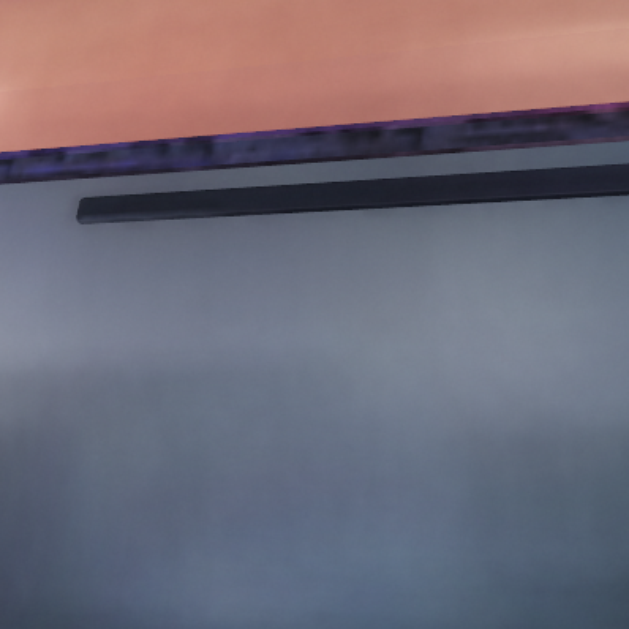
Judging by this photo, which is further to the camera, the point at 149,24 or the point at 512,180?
the point at 149,24

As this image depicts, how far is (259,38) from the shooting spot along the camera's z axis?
0.202m

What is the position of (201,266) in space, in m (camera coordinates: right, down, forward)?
(-0.018, -0.008, 0.181)

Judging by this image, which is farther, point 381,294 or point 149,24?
point 149,24

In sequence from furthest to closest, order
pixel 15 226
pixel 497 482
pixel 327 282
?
pixel 15 226, pixel 327 282, pixel 497 482

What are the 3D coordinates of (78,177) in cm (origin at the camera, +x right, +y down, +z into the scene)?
(-4.2, -2.4, 19.6)

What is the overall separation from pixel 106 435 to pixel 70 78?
7.6 cm

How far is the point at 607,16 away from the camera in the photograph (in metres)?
0.184

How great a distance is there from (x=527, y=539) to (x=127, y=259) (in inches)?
3.16

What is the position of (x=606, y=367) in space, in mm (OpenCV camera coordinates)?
(40, 7, 155)

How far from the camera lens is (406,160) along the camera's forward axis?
7.06 inches

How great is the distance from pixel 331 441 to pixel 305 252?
0.033 meters

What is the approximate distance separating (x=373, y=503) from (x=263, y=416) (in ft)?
0.072

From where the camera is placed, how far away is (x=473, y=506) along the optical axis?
0.151 meters

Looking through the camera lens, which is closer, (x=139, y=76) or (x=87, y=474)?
(x=87, y=474)

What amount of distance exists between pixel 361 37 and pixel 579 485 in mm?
89

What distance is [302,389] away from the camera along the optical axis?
166 millimetres

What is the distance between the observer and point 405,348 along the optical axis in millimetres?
164

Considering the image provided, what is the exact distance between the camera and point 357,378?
16.4 centimetres

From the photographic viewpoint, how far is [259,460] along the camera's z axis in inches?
6.39

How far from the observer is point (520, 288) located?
164mm

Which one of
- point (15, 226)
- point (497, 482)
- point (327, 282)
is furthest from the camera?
point (15, 226)
